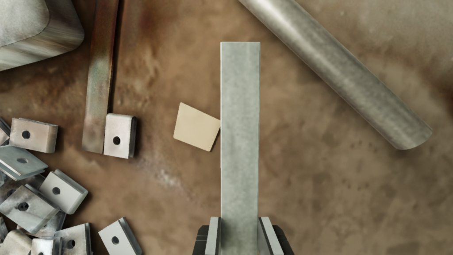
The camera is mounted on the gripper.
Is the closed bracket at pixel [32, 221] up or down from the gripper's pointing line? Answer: Go down.
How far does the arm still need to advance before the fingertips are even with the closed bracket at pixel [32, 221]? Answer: I'd say 6.6 centimeters.
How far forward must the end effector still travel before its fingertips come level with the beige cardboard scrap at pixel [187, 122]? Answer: The beige cardboard scrap at pixel [187, 122]: 6.6 centimeters.
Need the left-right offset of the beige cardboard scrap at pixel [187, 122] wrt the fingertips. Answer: Best guess: 4.5 centimeters left.
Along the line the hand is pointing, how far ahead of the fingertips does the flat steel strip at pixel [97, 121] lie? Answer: I'd say 8.3 centimeters.
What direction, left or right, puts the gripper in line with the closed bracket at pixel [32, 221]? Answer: Left, judging by the image.
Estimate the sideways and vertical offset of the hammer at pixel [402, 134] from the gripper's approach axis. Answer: Move 12.4 centimeters right and 6.3 centimeters up.
